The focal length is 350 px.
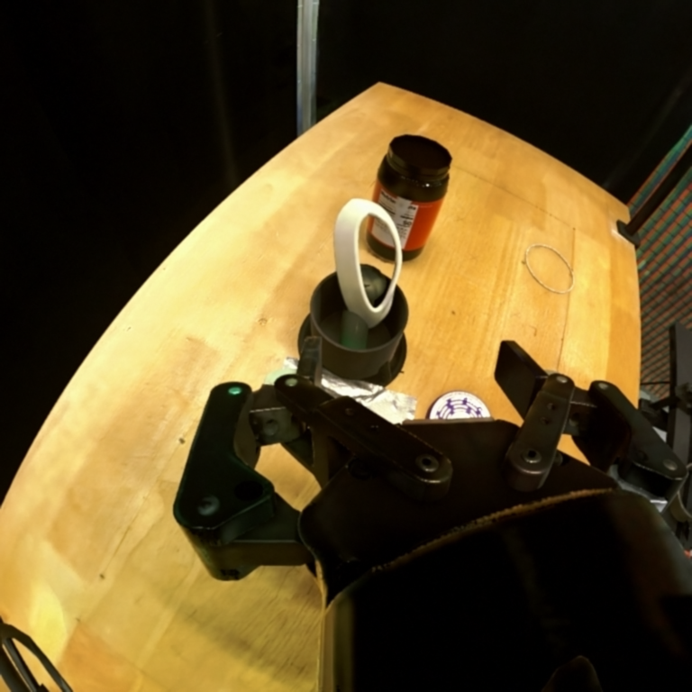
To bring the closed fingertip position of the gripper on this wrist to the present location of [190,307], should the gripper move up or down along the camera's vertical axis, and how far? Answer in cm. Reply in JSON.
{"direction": "up", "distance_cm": 3.9}

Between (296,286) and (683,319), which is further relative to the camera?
(683,319)

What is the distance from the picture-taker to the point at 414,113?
55.4 centimetres

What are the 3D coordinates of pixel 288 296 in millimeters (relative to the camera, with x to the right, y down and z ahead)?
(-58, -50, 353)

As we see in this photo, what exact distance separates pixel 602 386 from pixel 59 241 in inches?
24.28

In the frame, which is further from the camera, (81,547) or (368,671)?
(81,547)

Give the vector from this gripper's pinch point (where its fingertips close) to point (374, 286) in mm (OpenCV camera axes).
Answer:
(-8, -47, 103)

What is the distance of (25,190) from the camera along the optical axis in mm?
287

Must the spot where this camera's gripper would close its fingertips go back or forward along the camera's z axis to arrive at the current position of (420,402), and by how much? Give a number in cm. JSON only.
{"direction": "forward", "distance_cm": 14.5}

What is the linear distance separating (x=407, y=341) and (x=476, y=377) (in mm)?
78

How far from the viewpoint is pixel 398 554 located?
60 millimetres

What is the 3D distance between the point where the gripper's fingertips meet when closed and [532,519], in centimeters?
13.7

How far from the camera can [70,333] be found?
49.6 cm

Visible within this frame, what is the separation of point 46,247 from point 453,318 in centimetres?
56.3

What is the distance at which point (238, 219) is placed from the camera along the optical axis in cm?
39.4

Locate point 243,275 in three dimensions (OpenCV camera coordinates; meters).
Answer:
(-0.109, -0.076, 0.360)

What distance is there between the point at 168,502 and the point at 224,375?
0.128m

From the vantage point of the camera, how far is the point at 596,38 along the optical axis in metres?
0.357

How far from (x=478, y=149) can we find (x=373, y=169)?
22.3 centimetres

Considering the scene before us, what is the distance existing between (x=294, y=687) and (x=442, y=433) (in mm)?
293

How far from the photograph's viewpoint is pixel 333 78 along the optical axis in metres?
0.635

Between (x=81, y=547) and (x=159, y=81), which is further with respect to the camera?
(x=159, y=81)

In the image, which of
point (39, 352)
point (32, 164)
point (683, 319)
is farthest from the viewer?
point (683, 319)

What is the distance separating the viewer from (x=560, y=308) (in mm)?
384

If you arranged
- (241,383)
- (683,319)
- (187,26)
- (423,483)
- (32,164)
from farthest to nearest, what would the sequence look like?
(683,319) > (187,26) > (32,164) > (241,383) > (423,483)

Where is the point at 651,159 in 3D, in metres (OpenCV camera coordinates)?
(0.724, -0.442, 0.521)

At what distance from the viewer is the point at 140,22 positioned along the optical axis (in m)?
0.269
